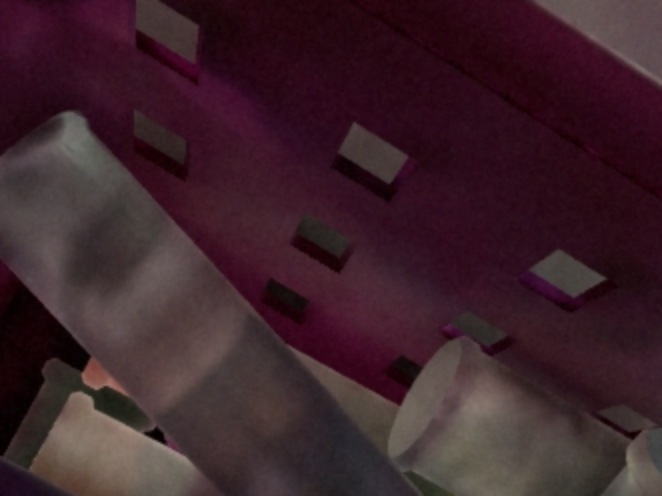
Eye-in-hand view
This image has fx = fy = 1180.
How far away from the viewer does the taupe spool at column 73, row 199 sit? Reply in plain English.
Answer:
Somewhere near 112 millimetres.
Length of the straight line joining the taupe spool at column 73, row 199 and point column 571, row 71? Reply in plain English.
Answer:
roughly 50 millimetres
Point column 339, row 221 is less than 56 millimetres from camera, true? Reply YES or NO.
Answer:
NO
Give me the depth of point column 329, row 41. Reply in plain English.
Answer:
Around 91 millimetres.
